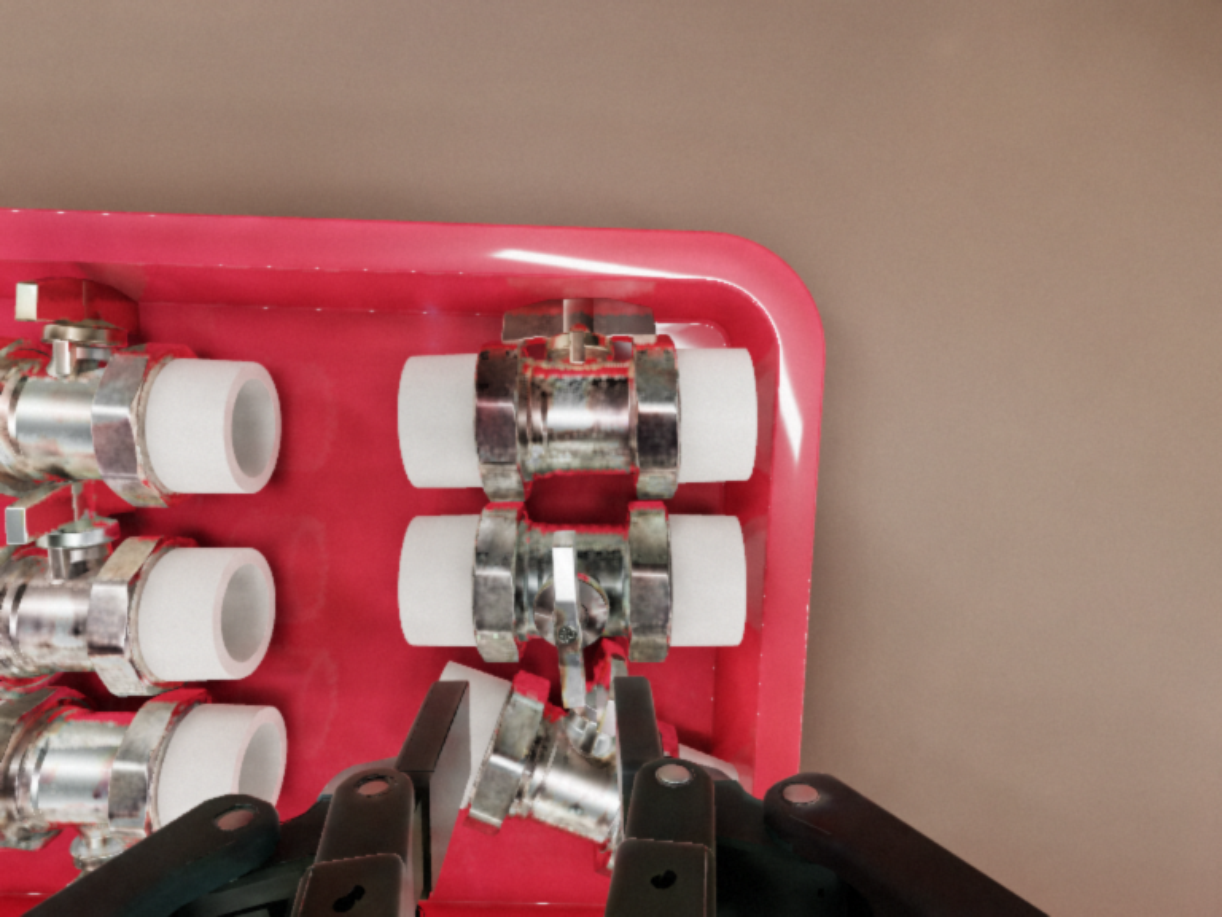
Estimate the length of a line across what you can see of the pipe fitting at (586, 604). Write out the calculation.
Actual size ≈ 10.1 cm
Endpoints: (399, 604), (746, 604)
Apparent size = 746 - 399 = 347 px
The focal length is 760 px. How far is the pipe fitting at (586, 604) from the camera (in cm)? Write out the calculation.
Distance from the camera = focal length * actual size / apparent size = 760 * 10.1 / 347 = 22.1 cm
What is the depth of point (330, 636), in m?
0.27
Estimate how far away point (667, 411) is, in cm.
21.0
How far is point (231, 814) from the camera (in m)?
0.11
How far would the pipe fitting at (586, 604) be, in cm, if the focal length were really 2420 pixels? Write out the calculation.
Distance from the camera = focal length * actual size / apparent size = 2420 * 10.1 / 347 = 70.4 cm
